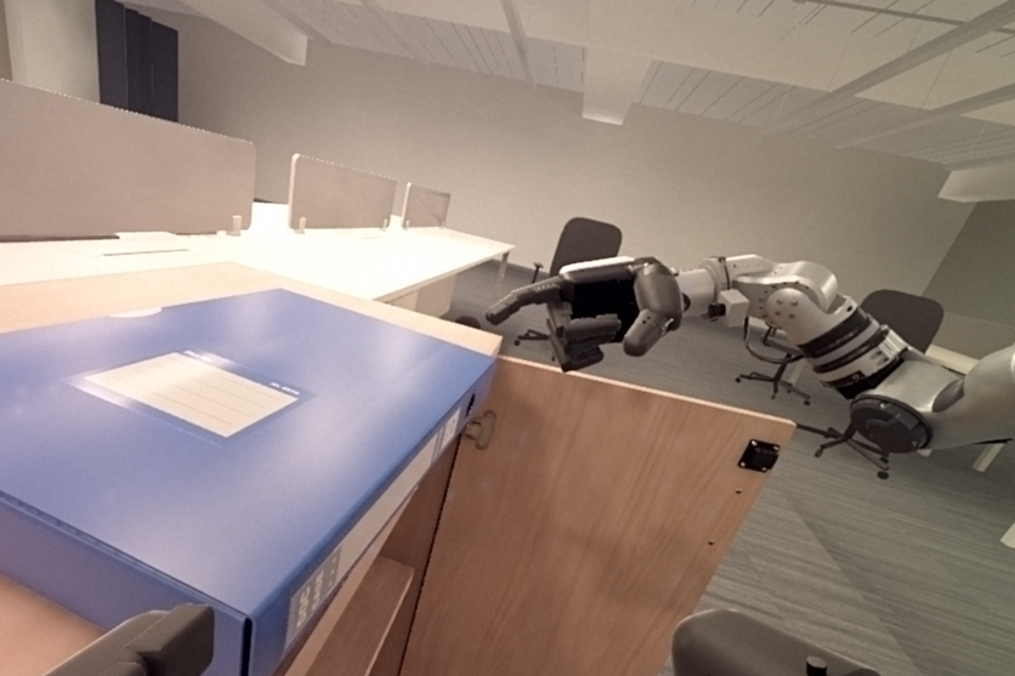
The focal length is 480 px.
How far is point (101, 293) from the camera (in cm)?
46.1
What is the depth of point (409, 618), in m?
0.832
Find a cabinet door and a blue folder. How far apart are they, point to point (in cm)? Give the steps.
Cabinet door: pixel (519, 589), depth ≈ 78.7 cm
Blue folder: pixel (135, 431), depth ≈ 19.9 cm
Difference in the image plane ≈ 39.1 cm
Depth difference = 78.7 - 19.9 = 58.8 cm
Straight-line distance = √(difference in the image plane² + depth difference²) = √(39.1² + 58.8²) = 70.6 cm
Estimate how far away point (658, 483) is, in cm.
70.2
